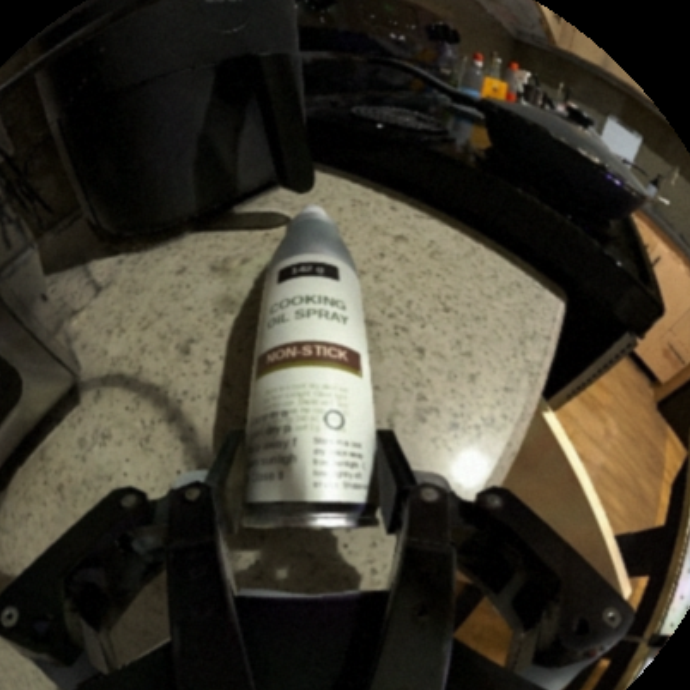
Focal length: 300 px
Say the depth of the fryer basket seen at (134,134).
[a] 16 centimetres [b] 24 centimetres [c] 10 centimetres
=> [a]
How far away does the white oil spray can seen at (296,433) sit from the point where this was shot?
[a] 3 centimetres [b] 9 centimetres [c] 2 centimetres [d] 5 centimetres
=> [b]
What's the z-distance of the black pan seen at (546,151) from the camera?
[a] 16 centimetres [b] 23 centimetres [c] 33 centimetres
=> [b]
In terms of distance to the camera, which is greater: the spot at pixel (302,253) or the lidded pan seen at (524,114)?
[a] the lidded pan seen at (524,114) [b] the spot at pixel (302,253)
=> [a]
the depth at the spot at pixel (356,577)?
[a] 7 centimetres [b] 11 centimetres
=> [b]
